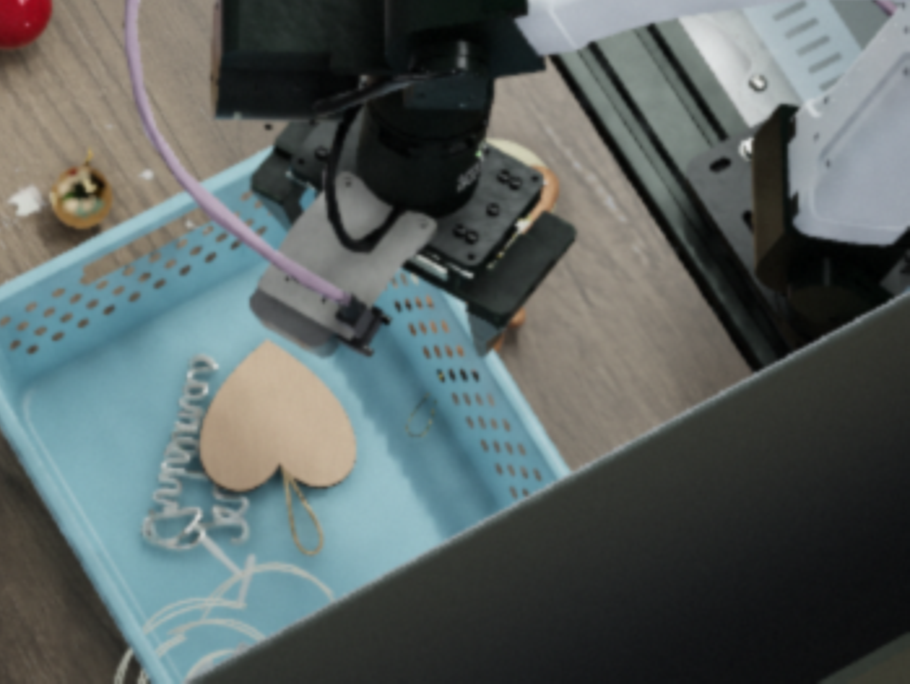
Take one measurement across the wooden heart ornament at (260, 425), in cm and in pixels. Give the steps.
Real span ≈ 7.3 cm
Edge pixels: (218, 392), (337, 485)
Apparent span = √((337 - 218)² + (485 - 392)²) = 151 px
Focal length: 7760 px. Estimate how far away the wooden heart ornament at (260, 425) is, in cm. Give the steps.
Depth = focal length · real span / apparent span = 7760 · 7.3 / 151 = 375.2 cm
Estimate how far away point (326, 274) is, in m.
3.524
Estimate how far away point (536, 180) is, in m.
3.553
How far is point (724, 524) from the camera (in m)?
2.831
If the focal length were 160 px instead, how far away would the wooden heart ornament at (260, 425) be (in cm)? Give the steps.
Depth = focal length · real span / apparent span = 160 · 7.3 / 151 = 7.7 cm
